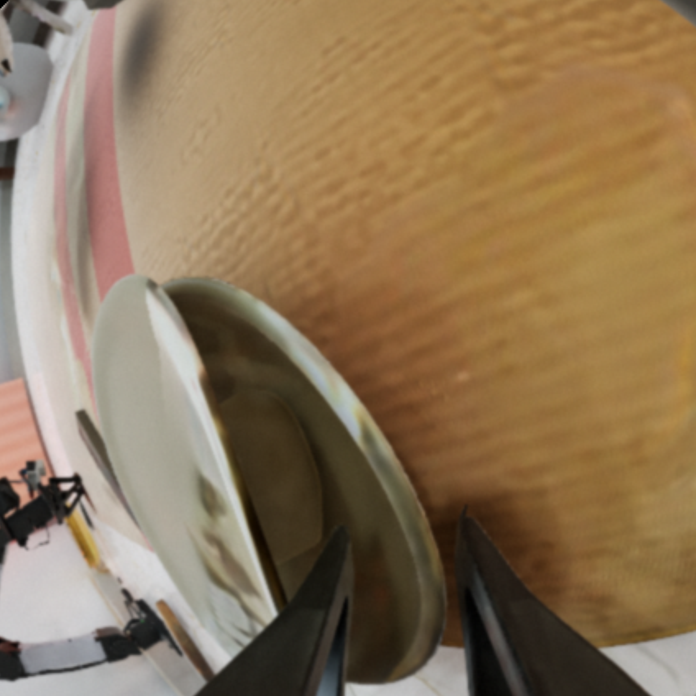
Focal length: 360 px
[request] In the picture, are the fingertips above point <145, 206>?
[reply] no
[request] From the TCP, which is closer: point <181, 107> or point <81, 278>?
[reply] point <181, 107>
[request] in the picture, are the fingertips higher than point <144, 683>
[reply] yes
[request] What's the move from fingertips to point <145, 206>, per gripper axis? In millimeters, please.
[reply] left 142 / up 95 / forward 117
